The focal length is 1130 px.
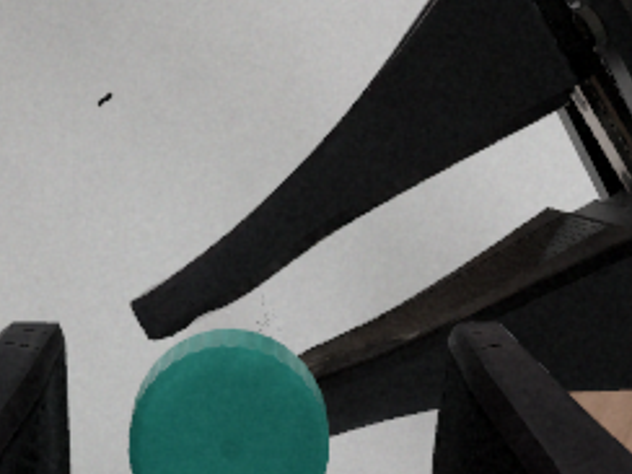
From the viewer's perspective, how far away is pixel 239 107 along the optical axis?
480 millimetres

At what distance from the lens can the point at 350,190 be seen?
158mm

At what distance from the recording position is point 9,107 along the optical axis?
1.367 feet

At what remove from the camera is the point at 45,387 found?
103 mm

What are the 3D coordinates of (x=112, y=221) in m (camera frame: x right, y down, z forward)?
(-0.078, -0.006, 0.429)

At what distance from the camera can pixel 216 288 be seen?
16.2 centimetres

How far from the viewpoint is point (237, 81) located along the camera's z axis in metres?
0.483

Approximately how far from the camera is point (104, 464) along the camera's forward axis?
0.401 meters

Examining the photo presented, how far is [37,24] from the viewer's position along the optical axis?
1.422ft

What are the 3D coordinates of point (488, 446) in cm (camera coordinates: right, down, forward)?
(1.5, 1.8, 10.1)

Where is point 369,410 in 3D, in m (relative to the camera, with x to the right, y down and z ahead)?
(0.007, 0.024, 0.163)

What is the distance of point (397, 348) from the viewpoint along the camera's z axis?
6.39 inches
